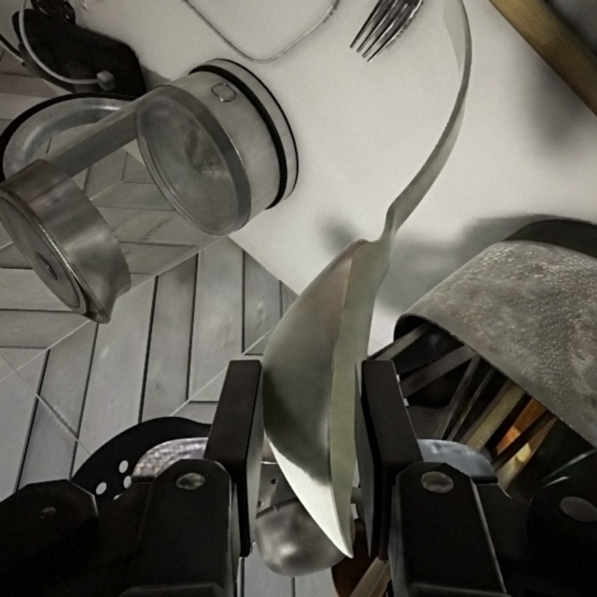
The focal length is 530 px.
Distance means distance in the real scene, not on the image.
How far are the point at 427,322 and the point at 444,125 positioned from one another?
157 millimetres

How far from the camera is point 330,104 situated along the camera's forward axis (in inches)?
17.57

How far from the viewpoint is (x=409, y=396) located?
13.79 inches

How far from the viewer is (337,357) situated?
0.17 m

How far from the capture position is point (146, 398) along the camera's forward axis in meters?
0.56

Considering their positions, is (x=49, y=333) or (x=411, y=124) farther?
(x=49, y=333)

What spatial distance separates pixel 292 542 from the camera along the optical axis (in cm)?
27.4

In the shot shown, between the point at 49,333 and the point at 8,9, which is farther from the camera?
the point at 8,9

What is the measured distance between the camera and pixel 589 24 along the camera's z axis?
288 millimetres

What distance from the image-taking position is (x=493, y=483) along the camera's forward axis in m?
0.09

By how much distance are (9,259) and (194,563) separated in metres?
0.66

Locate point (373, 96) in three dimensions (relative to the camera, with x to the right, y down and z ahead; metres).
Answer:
(0.058, -0.156, 0.412)

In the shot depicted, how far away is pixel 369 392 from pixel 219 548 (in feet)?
0.16

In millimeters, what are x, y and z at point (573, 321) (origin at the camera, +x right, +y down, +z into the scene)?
(146, 12, 282)

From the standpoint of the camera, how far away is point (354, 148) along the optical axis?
458 millimetres

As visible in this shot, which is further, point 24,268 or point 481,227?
point 24,268

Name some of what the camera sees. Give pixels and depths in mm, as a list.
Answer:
- glass electric kettle (87, 239): 401 mm
- silver fork (404, 3): 345 mm
- white utensil (308, 416): 102 mm

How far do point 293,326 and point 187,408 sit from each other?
47.9 cm
